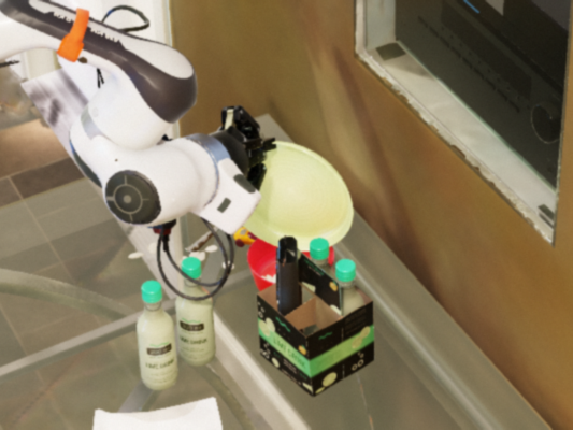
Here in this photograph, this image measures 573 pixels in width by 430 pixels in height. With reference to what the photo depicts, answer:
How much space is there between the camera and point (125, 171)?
7.523 ft

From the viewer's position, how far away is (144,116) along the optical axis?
7.582 feet

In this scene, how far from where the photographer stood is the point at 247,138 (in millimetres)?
2564

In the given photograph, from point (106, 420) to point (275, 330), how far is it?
247 millimetres

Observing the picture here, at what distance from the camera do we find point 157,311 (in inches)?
98.57

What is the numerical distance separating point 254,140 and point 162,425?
1.265 feet

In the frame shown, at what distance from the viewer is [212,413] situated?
2.541 m

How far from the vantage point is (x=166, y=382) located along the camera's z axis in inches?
101.15

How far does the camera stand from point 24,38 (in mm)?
2268

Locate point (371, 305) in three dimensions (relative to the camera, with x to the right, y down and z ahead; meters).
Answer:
(0.110, 0.118, 2.544)

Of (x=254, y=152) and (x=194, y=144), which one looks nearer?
(x=194, y=144)

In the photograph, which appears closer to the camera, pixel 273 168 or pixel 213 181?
pixel 213 181

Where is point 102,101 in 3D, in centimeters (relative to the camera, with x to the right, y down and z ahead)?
(-21.8, -13.4, 233.0)

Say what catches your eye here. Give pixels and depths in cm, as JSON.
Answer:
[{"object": "cardboard bottle carrier", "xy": [289, 355], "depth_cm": 255.7}, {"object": "black remote", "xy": [283, 298], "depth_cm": 252.4}]

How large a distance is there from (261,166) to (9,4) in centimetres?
45.1

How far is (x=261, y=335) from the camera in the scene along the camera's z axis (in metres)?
2.599

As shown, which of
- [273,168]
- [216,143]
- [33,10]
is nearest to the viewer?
[33,10]

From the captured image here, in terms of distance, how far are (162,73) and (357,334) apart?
47.6 cm
